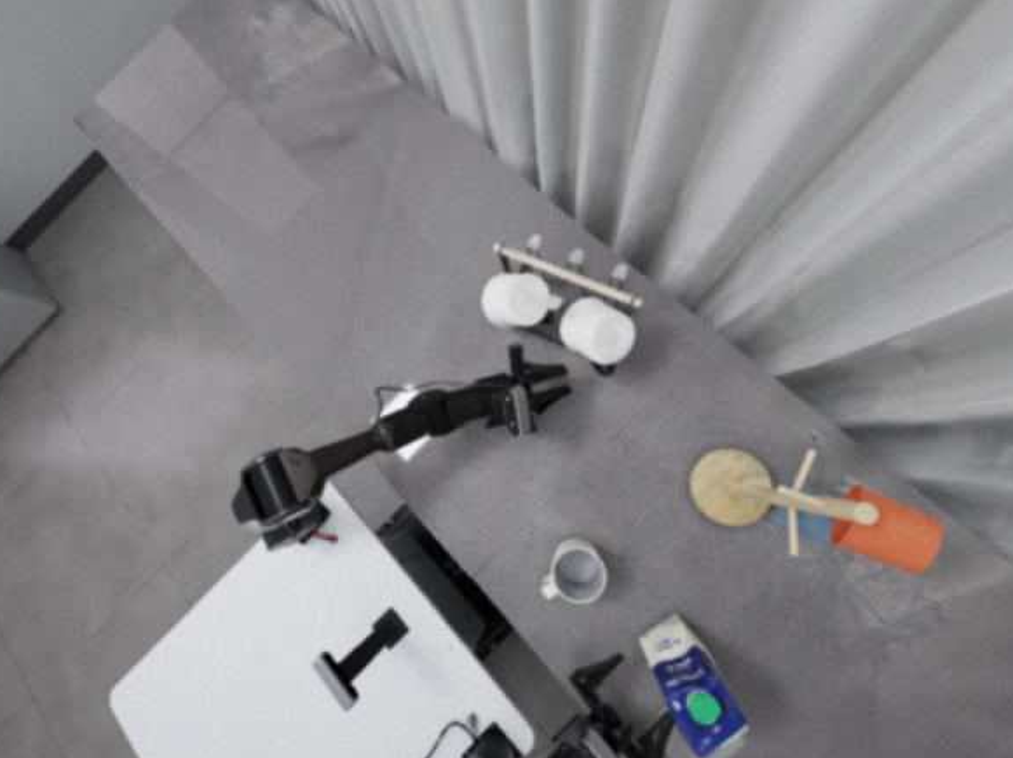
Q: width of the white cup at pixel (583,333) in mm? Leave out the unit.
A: 119
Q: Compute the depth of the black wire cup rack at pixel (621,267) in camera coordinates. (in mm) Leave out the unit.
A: 690
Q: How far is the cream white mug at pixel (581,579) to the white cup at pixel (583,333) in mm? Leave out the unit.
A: 426
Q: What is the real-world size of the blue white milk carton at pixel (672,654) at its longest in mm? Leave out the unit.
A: 191
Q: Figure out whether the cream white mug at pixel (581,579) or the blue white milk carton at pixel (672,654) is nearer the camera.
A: blue white milk carton
